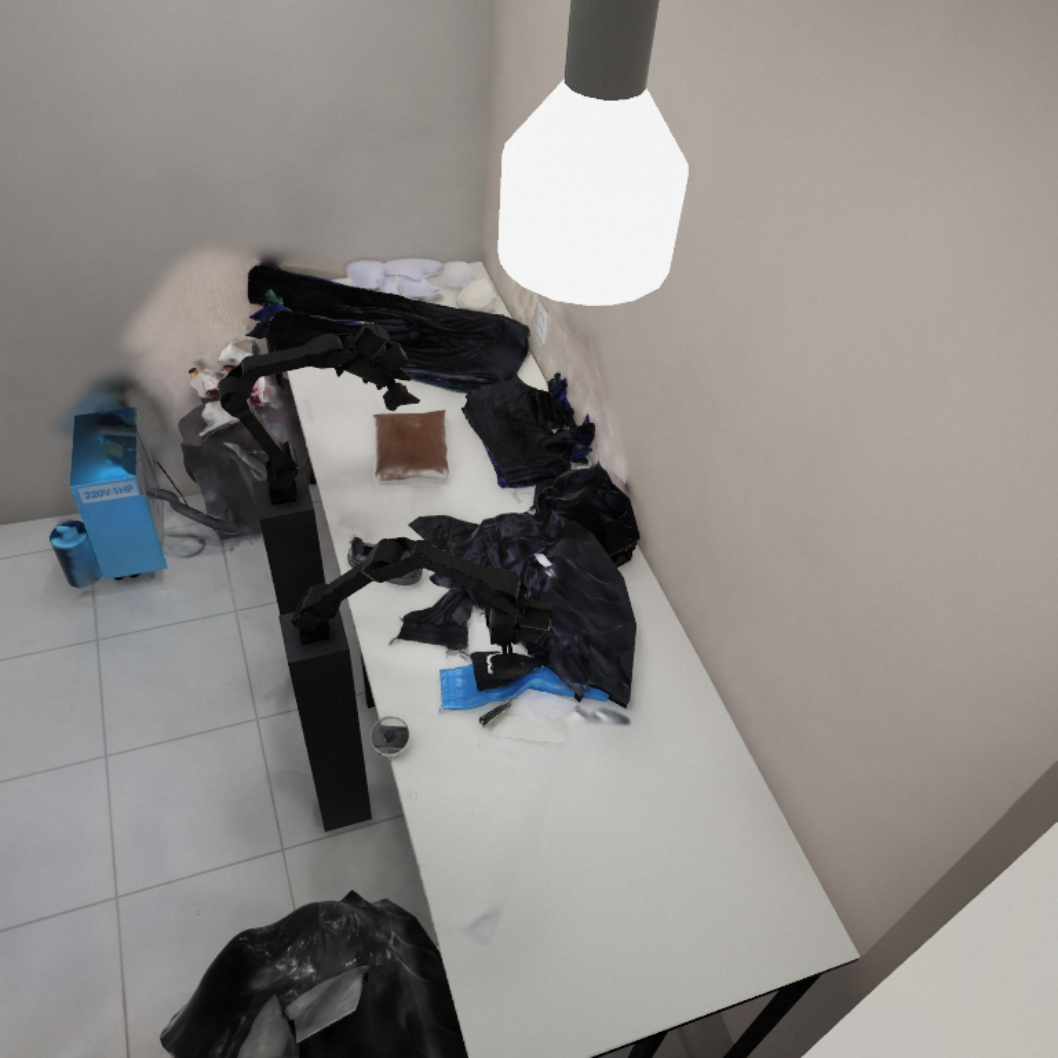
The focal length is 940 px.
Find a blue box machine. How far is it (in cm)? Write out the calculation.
Location: (137, 539)
Edge pixels: (71, 461), (167, 567)
Apparent size = sqrt((167 - 71)^2 + (567 - 461)^2) = 143 px
Real size: about 49.3 cm
Distance from the camera = focal length * real size / apparent size = 940 * 49.3 / 143 = 324.1 cm
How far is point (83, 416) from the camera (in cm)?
306.9
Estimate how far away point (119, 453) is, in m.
2.971
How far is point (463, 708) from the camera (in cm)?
205.5
